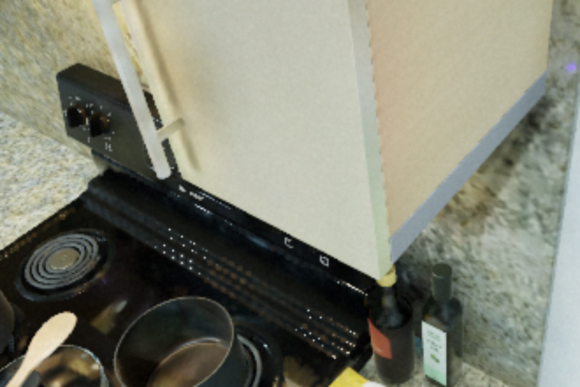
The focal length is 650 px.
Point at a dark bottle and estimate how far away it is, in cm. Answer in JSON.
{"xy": [389, 315], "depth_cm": 99.2}
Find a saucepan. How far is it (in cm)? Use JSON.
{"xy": [194, 370], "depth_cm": 106.3}
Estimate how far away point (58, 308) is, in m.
1.20
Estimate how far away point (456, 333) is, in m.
0.99
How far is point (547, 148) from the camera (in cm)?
74.0
